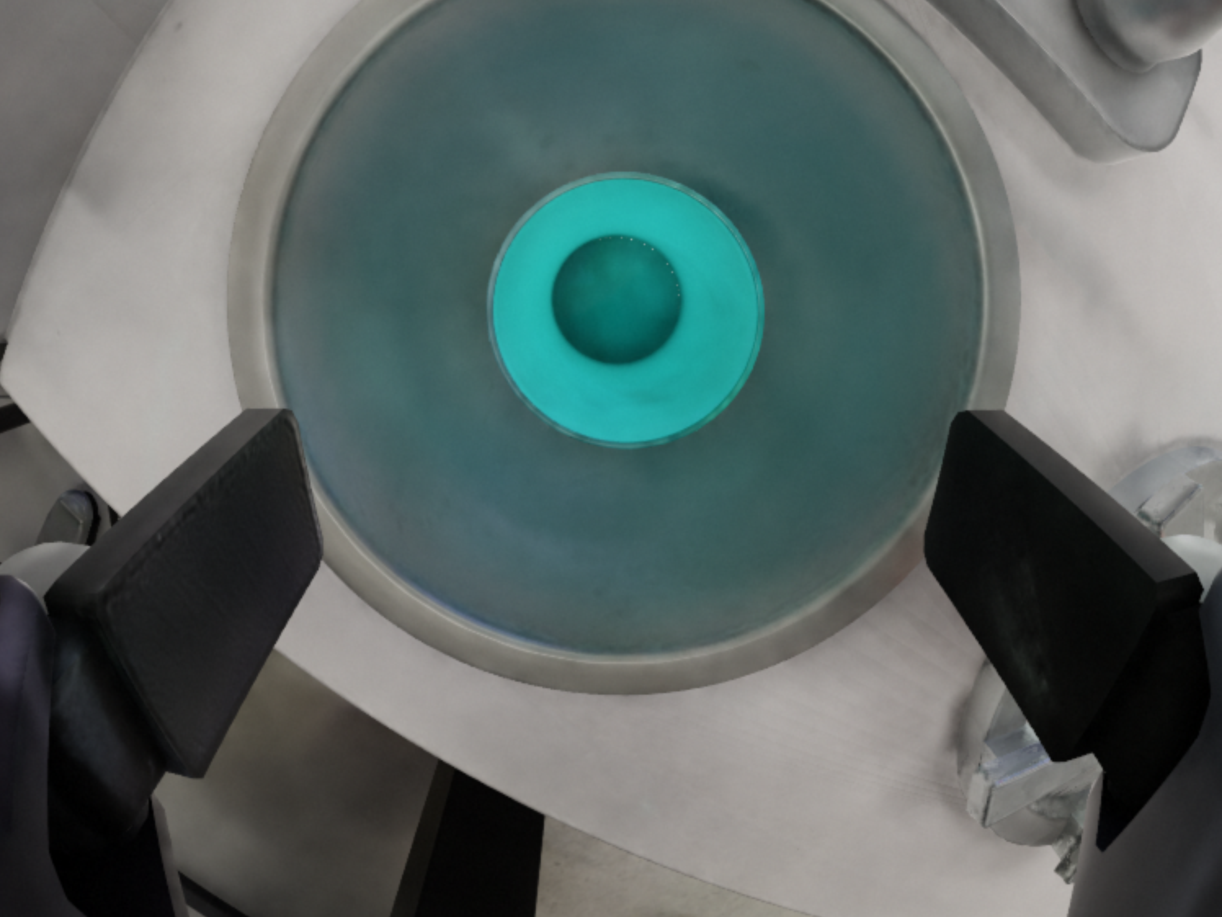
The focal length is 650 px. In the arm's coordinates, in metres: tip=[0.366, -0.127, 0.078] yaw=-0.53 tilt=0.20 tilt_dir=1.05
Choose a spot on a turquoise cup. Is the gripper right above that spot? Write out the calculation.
Turquoise cup: at (595, 291)
Spot straight below the gripper: (615, 361)
Offset right in the image ≈ -0.005 m
Offset up in the image ≈ 0.019 m
Image right, in the arm's axes = (cos(yaw), sin(yaw)) = (cos(-0.53), sin(-0.53)) = (0.863, -0.506)
Image up, in the arm's axes = (-sin(yaw), cos(yaw)) = (0.506, 0.863)
Move = offset right * image right + offset up * image up = -0.005 * (0.863, -0.506) + 0.019 * (0.506, 0.863) = (0.005, 0.019) m
New position = tip + move = (0.366, -0.127) + (0.005, 0.019) = (0.371, -0.108) m
Distance to move = sqrt(0.005^2 + 0.019^2) = 0.01965 m
Lined up (within 0.02 m)? 0.01965 < 0.02, so yes
